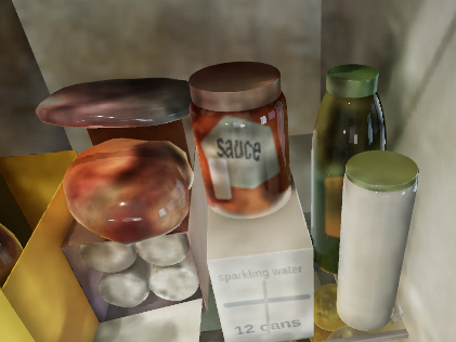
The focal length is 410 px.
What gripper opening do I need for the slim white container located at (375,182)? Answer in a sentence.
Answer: Edge to edge, the slim white container located at (375,182) spans 5.4 centimetres.
